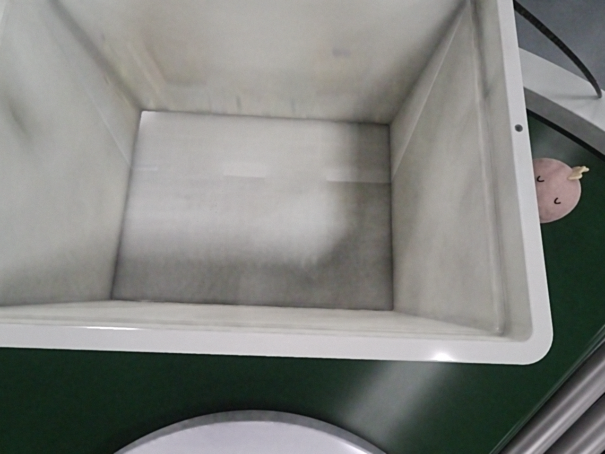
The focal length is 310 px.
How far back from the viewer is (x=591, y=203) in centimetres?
44.8

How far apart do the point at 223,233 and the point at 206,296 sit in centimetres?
8.3

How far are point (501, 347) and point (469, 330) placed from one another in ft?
0.09

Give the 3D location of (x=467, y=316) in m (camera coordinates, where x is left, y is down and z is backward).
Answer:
(-0.126, 0.068, -0.235)

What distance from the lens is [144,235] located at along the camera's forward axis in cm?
40.5

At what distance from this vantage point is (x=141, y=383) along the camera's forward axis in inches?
14.78

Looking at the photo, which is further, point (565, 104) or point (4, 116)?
point (565, 104)

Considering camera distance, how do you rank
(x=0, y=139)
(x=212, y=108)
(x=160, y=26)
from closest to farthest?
(x=0, y=139) < (x=160, y=26) < (x=212, y=108)

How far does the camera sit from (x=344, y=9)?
0.897ft

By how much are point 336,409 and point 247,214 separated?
10.64 inches

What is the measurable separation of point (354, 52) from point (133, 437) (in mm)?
501

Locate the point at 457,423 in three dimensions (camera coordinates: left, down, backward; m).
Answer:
(-0.192, 0.243, -0.381)

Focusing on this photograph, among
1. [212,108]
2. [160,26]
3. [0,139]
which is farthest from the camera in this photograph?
[212,108]

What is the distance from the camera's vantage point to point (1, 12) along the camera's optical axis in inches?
9.18

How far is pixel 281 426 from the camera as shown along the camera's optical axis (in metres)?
0.34

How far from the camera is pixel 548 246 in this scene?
1.417 ft

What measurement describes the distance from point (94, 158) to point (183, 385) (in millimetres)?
286

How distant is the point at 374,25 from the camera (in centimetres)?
28.9

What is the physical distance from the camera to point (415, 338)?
0.18 metres

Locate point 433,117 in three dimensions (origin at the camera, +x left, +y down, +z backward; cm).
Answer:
(-13.2, -11.1, -31.0)

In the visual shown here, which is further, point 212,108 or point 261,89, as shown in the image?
point 212,108

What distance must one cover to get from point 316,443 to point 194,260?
25.6cm

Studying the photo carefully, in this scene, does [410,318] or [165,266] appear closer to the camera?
[410,318]
